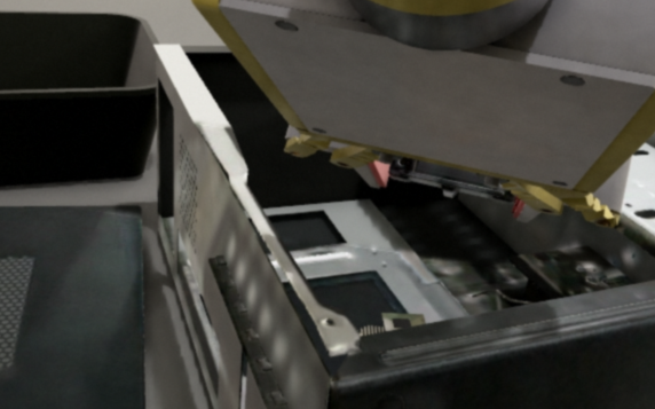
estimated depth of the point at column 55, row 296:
53.5 cm
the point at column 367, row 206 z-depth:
70.2 cm
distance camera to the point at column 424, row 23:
11.2 cm
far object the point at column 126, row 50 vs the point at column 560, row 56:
The point at column 126, row 50
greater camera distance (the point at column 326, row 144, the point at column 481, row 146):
The point at column 326, row 144
